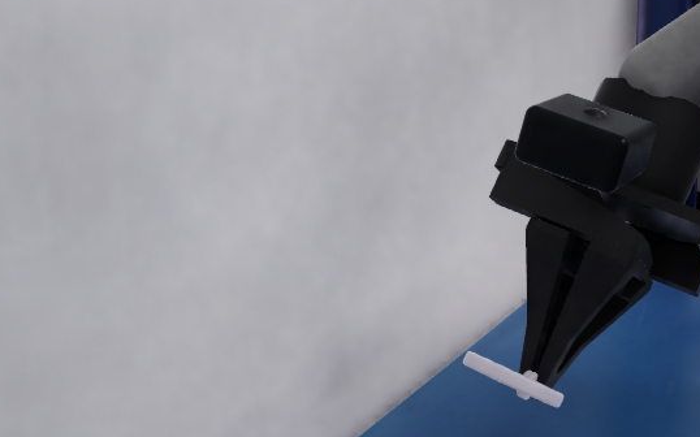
The distance from the camera to the surface at (x=35, y=280) comes out to 43.5 cm.
The photo places the surface at (x=57, y=333) at a depth of 44.9 cm.
The photo places the surface at (x=402, y=255) at a depth of 62.6 cm.
The distance from the camera to the surface at (x=400, y=258) exceeds that to the surface at (x=172, y=202) by 14.3 cm.
Looking through the camera, the surface at (x=362, y=428) is about 63.2 cm away.
Measured from the camera, the surface at (x=195, y=217) is 49.5 cm away.
